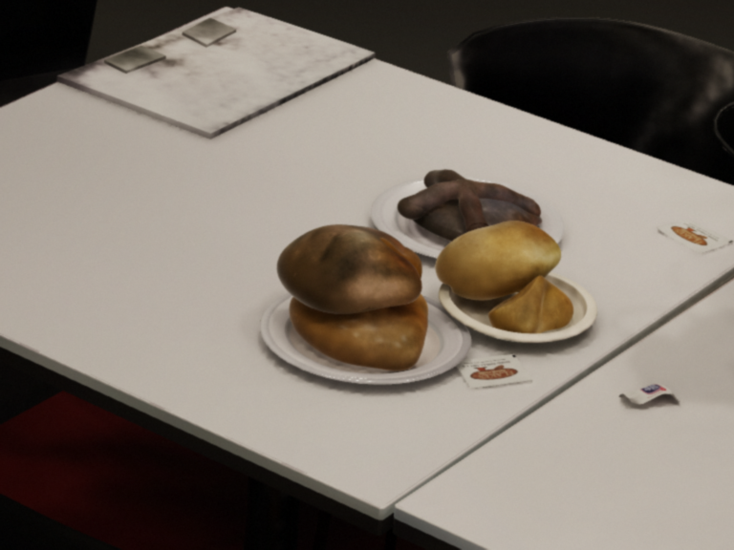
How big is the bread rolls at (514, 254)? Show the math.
Actual size ≈ 11.4 cm
Opposite edges: (437, 278), (557, 242)
Size in the image = √((557 − 437)² + (278 − 242)²) = 125 px
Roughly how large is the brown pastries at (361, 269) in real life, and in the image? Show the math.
Actual size ≈ 12.9 cm
Opposite edges: (277, 269), (422, 269)
Size in the image = 422 − 277 = 145 px
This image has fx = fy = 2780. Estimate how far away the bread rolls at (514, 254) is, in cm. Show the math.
Distance from the camera = focal length × actual size / size in the image = 2780 × 11.4 / 125 = 253.5 cm
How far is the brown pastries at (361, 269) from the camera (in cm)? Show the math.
Distance from the camera = focal length × actual size / size in the image = 2780 × 12.9 / 145 = 247.3 cm
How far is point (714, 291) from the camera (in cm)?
265.4
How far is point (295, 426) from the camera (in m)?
2.36
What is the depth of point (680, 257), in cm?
271.2
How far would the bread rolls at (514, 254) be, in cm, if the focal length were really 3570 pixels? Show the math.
Distance from the camera = focal length × actual size / size in the image = 3570 × 11.4 / 125 = 325.6 cm
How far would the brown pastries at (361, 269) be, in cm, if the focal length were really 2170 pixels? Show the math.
Distance from the camera = focal length × actual size / size in the image = 2170 × 12.9 / 145 = 193.1 cm
